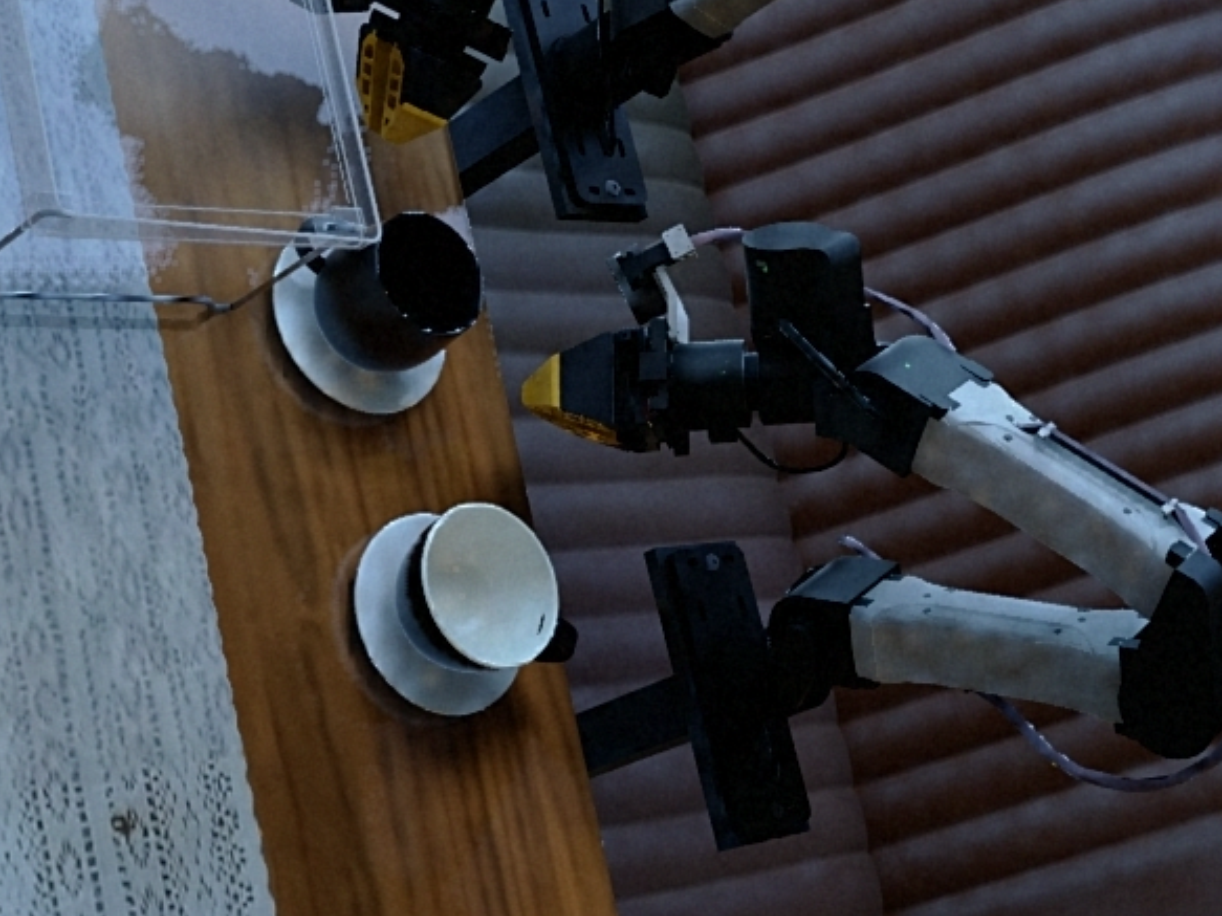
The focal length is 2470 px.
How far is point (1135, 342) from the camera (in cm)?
225.7
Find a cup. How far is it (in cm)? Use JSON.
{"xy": [504, 602], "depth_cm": 156.2}
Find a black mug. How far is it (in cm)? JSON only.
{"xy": [390, 315], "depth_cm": 151.7}
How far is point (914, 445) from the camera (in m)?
1.512
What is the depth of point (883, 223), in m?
2.370
